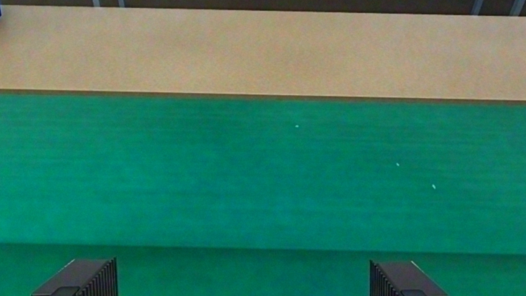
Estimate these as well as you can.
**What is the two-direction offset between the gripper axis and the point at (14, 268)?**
Left: 16.8 cm, down: 7.2 cm

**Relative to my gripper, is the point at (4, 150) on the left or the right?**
Left

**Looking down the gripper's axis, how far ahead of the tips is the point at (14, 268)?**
17.7 cm

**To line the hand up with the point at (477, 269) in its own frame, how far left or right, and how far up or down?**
Right: 16.4 cm, down: 7.5 cm

